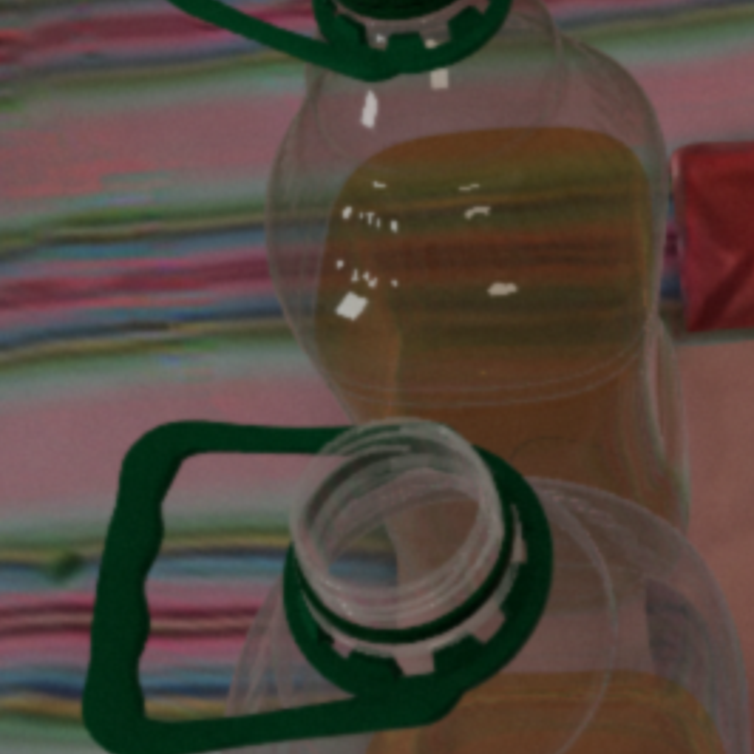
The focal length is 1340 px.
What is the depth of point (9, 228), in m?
0.666
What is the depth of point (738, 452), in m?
0.552
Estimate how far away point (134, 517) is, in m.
0.256
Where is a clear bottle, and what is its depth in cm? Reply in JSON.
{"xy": [392, 236], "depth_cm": 35.3}
